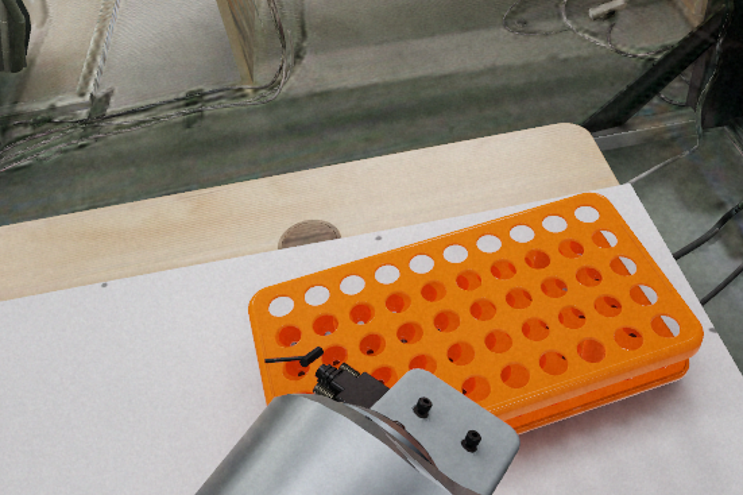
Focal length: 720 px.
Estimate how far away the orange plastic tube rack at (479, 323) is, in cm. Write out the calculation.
Physical size: about 23.7 cm
Opposite edges: (265, 398), (667, 279)
Apparent size = sqrt((667 - 265)^2 + (398 - 279)^2) = 419 px
Distance from the camera = focal length * physical size / apparent size = 720 * 23.7 / 419 = 40.7 cm
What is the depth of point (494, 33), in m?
1.931
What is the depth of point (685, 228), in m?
1.371
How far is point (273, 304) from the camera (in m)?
0.494
